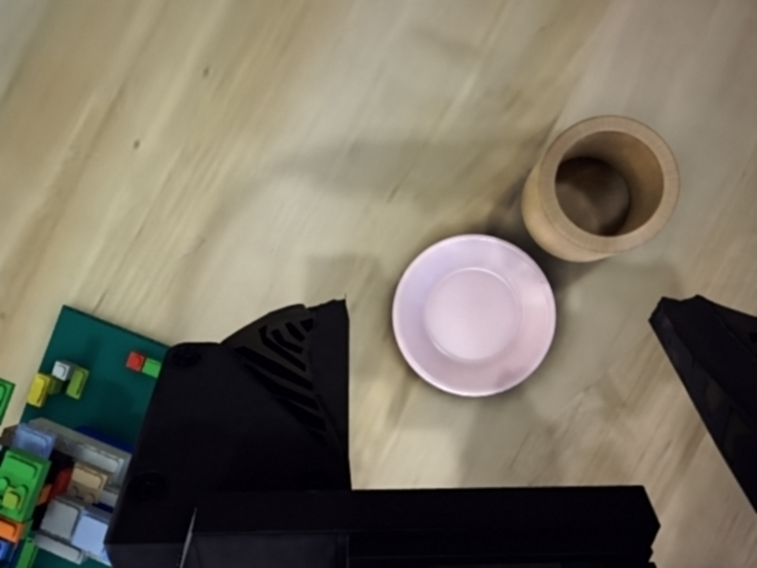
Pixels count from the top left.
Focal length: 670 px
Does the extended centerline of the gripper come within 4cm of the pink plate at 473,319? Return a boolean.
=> False
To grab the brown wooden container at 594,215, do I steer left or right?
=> right
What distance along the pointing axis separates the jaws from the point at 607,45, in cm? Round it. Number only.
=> 18
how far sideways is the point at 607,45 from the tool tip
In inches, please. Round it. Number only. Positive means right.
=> 3
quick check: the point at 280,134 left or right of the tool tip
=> left
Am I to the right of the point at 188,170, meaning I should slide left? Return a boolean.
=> True
